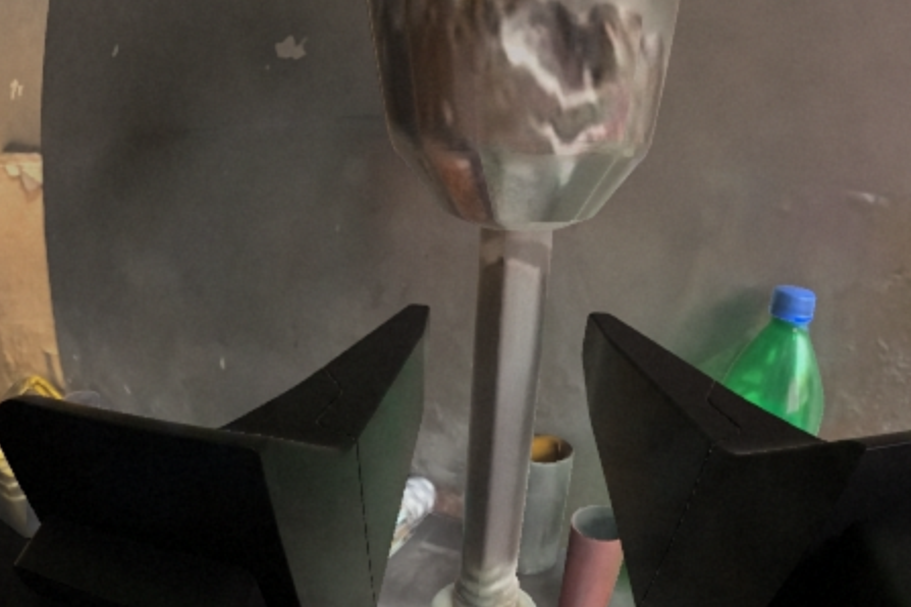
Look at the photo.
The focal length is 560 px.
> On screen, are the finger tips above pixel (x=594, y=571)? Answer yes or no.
Yes
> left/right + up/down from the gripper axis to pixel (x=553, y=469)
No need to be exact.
0.06 m right; 0.25 m down
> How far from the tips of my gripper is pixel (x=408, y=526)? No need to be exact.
0.41 m
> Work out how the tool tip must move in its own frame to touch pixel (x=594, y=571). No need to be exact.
0.08 m right; 0.28 m down; 0.14 m forward
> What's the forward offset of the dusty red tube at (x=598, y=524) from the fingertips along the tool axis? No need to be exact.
0.18 m
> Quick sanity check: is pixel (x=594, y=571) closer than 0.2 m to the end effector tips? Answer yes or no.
No
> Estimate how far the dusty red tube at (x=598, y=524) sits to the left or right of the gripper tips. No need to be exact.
0.09 m right
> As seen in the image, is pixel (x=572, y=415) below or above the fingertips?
Below
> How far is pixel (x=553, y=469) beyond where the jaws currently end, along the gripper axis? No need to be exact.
0.21 m
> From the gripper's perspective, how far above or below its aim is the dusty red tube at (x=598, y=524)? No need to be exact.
0.28 m down
